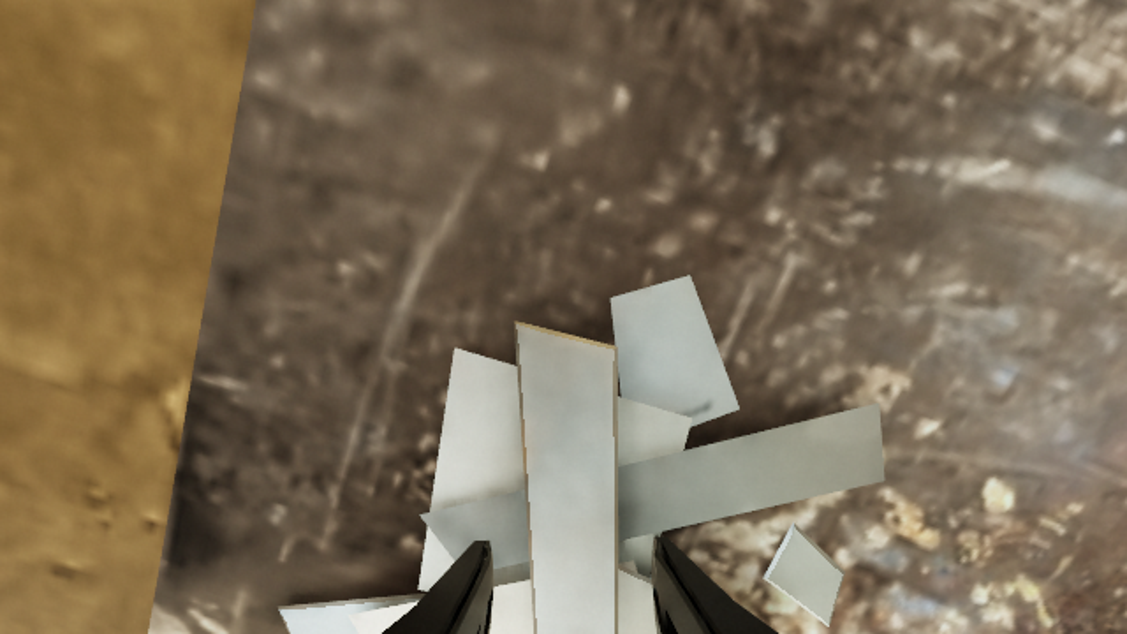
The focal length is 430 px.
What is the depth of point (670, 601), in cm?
9.2
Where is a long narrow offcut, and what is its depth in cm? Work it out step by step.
Pixel: (698, 479)
Edges: (740, 436), (757, 509)
Size in pixels = √((757 - 740)² + (509 - 436)²) = 75 px
Real size ≈ 2.4 cm
Distance = focal length × real size / size in pixels = 430 × 2.4 / 75 = 13.8 cm
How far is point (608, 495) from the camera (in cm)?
12.4
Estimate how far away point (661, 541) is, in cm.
11.2
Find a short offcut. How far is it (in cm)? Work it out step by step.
Pixel: (805, 564)
Edges: (792, 599), (825, 554)
Size in pixels = √((825 - 792)² + (599 - 554)²) = 56 px
Real size ≈ 2.0 cm
Distance = focal length × real size / size in pixels = 430 × 2.0 / 56 = 15.4 cm
